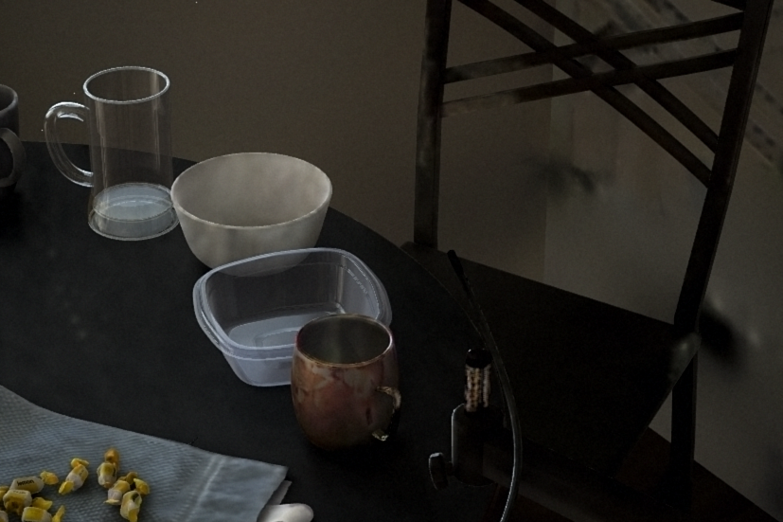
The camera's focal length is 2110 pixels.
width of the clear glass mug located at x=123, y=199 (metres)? 0.13 meters.
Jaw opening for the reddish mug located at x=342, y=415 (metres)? 0.09 meters.
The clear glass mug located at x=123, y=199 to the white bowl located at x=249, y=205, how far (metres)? 0.13 meters.
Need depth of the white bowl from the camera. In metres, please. 2.16 meters.
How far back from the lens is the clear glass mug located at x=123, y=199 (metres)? 2.13 meters.
